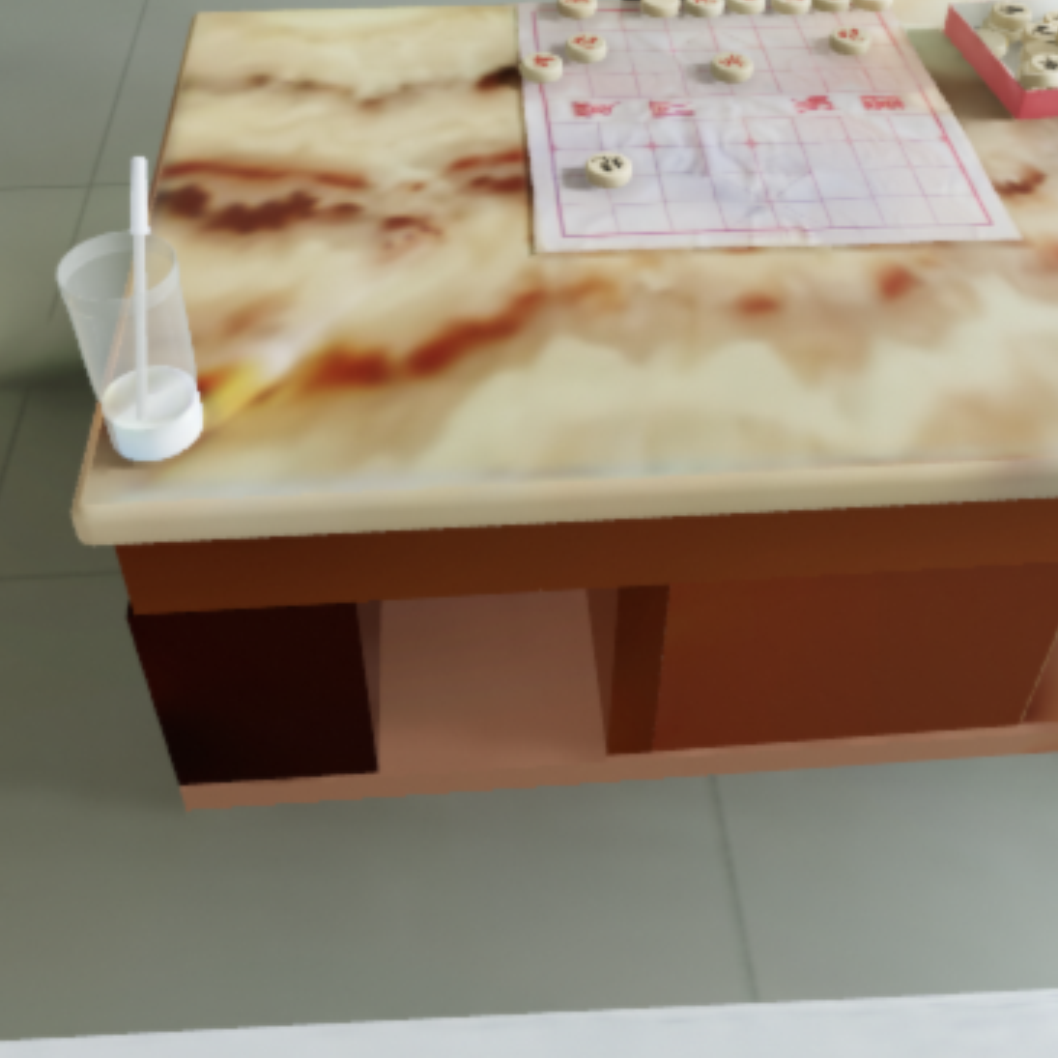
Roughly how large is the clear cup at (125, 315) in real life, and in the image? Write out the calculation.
Actual size ≈ 14.3 cm
Edges: (111, 232), (143, 422)
Size in the image = sqrt((143 - 111)^2 + (422 - 232)^2) = 193 px
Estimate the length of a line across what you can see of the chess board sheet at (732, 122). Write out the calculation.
Actual size ≈ 45.1 cm
Edges: (527, 127), (956, 117)
Size in the image = sqrt((956 - 527)^2 + (127 - 117)^2) = 429 px
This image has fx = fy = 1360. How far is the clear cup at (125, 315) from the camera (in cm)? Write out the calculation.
Distance from the camera = focal length * actual size / size in the image = 1360 * 14.3 / 193 = 100.8 cm
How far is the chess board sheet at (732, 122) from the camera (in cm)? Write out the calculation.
Distance from the camera = focal length * actual size / size in the image = 1360 * 45.1 / 429 = 143.0 cm
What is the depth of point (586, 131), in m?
1.406
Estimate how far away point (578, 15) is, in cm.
158.5
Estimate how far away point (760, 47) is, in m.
1.543
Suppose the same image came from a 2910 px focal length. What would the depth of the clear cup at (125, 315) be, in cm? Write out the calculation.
Distance from the camera = focal length * actual size / size in the image = 2910 * 14.3 / 193 = 215.6 cm
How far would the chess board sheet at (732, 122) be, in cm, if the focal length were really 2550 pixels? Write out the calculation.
Distance from the camera = focal length * actual size / size in the image = 2550 * 45.1 / 429 = 268.1 cm
